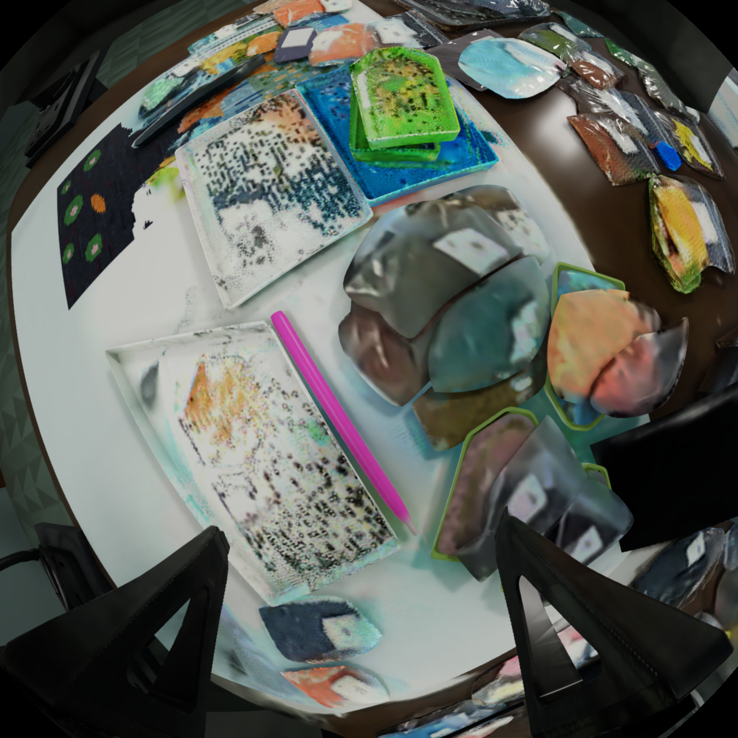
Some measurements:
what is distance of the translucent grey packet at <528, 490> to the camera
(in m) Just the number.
0.126
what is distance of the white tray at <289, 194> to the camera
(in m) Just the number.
0.147
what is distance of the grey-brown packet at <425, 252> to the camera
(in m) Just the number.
0.135
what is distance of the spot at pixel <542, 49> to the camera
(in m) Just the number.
0.135
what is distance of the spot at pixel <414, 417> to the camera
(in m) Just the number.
0.145
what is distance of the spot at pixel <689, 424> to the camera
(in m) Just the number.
0.103
